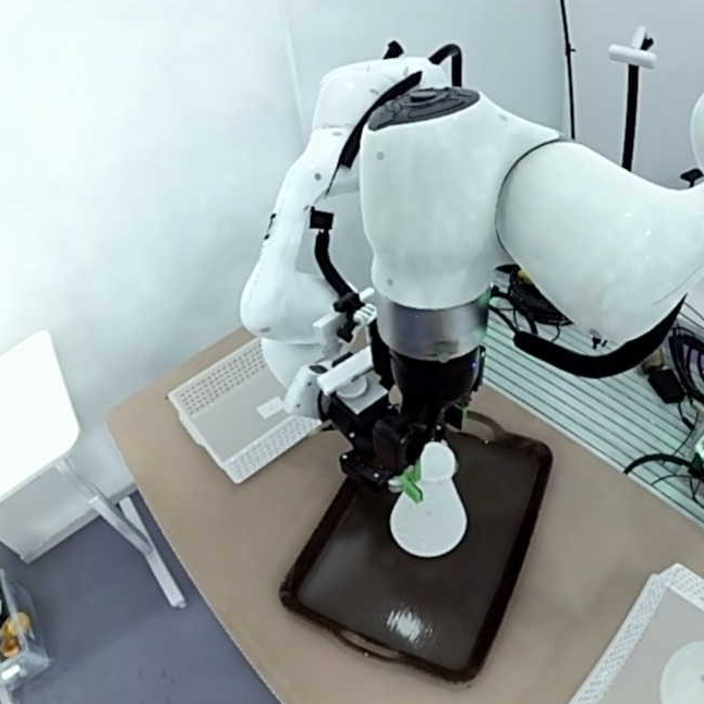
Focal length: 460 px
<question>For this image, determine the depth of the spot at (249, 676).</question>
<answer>1194 millimeters</answer>
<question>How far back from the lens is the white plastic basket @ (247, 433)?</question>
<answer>796 millimeters</answer>
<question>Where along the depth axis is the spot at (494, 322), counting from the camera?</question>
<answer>1155 millimeters</answer>
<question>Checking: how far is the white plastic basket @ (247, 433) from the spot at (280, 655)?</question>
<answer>394 millimeters</answer>
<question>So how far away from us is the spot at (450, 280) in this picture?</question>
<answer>287 millimeters</answer>
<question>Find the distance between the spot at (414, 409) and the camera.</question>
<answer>383 millimeters</answer>
